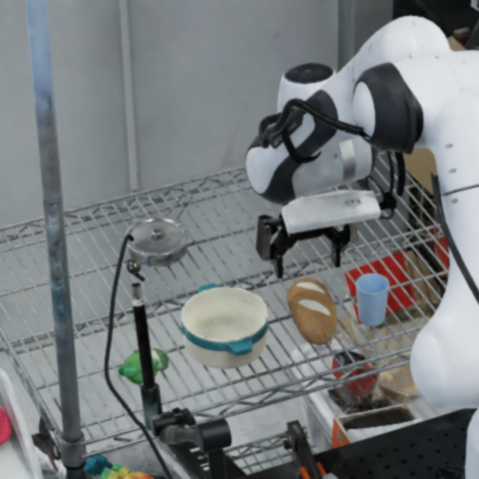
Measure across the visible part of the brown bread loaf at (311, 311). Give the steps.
Physical size ≈ 6.3 cm
Opposite edges: (294, 319), (334, 302)
Size in pixels = √((334 - 294)² + (319 - 302)²) = 43 px
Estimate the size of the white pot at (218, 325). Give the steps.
Physical size ≈ 12.4 cm
Opposite edges: (181, 326), (268, 326)
Size in pixels = 268 - 181 = 87 px
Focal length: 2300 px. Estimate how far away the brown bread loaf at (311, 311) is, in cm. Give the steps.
Distance = focal length · physical size / size in pixels = 2300 · 6.3 / 43 = 337.0 cm
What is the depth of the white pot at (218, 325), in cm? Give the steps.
Distance = focal length · physical size / size in pixels = 2300 · 12.4 / 87 = 327.8 cm
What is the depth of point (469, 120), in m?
2.640
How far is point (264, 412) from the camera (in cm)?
433.6
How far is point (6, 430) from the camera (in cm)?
297.7
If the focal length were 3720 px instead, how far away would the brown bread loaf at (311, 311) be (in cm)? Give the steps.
Distance = focal length · physical size / size in pixels = 3720 · 6.3 / 43 = 545.0 cm
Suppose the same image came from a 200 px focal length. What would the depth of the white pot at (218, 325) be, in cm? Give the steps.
Distance = focal length · physical size / size in pixels = 200 · 12.4 / 87 = 28.5 cm
